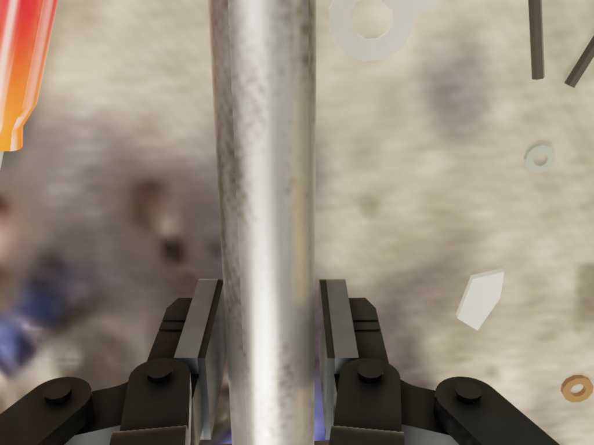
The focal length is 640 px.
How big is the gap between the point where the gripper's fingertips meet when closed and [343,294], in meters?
0.021

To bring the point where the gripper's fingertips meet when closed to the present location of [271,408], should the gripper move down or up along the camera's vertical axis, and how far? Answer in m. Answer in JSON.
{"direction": "down", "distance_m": 0.019}

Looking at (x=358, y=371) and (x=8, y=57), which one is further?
(x=8, y=57)

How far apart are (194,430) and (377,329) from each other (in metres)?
0.048

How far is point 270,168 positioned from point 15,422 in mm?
67

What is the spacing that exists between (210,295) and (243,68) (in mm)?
59

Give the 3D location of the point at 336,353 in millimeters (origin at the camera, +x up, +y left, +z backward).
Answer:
(-28, -8, -135)

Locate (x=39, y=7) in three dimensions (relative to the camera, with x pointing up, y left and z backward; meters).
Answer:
(0.055, 0.066, -0.163)

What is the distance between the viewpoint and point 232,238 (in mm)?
140

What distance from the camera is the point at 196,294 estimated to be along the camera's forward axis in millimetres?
157

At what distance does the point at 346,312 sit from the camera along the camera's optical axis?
0.150 metres

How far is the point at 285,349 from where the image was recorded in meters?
0.147

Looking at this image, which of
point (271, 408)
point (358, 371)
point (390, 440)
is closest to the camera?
point (390, 440)

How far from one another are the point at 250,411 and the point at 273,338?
2.2cm

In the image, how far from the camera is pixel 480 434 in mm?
111

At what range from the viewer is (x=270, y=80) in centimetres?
12.4

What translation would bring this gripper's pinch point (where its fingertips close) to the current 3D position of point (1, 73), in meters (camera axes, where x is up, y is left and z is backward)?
(0.065, 0.071, -0.001)

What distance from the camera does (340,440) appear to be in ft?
0.338

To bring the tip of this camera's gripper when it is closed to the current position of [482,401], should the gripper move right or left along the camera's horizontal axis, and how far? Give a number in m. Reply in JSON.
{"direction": "right", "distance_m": 0.041}

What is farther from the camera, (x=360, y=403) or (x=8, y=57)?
(x=8, y=57)

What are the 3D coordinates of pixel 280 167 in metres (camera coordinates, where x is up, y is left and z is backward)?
(0.011, 0.003, -0.131)

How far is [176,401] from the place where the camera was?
119 mm

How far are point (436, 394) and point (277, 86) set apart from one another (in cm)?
6.7

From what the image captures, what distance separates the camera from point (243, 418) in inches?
6.17

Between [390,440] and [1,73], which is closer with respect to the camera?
[390,440]

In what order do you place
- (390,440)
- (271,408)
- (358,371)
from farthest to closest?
(271,408) > (358,371) > (390,440)
